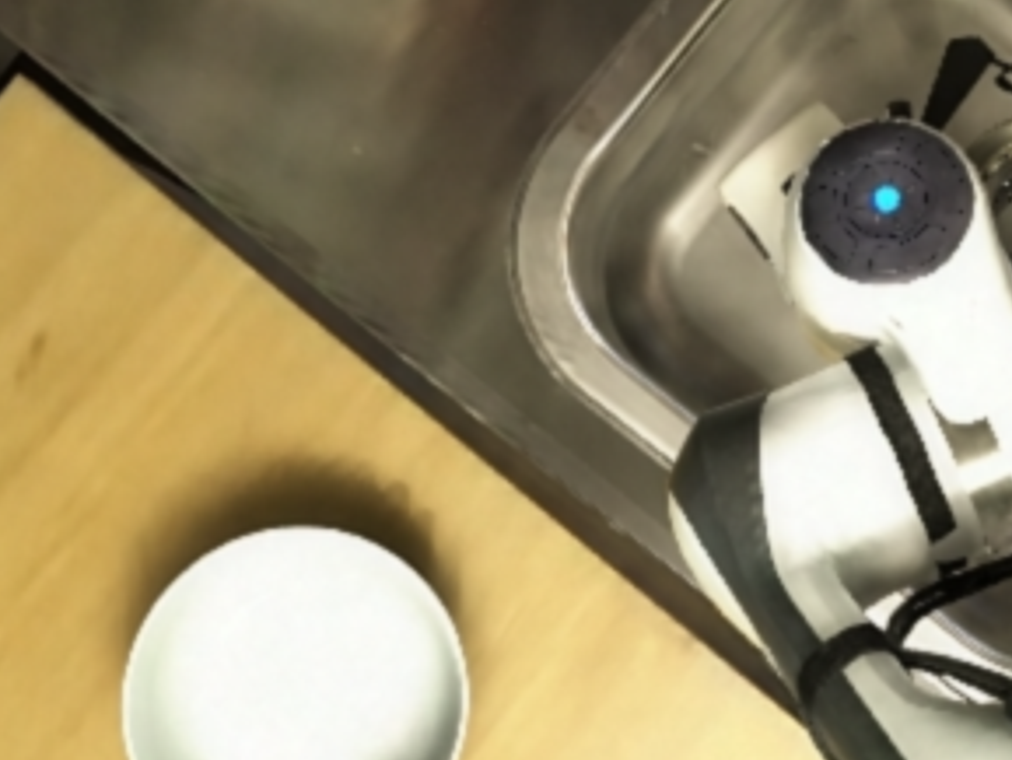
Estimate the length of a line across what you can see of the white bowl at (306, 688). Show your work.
Real size ~ 17.5 cm
Edge pixels: (122, 702), (469, 702)
Size in pixels = 469 - 122 = 347 px
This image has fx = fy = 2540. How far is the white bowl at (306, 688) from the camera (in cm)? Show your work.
Distance = focal length * real size / size in pixels = 2540 * 17.5 / 347 = 128.1 cm
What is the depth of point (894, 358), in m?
1.02
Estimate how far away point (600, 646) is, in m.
1.36
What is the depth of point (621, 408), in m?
1.38
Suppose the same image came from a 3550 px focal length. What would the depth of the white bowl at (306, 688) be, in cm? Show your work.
Distance = focal length * real size / size in pixels = 3550 * 17.5 / 347 = 179.0 cm
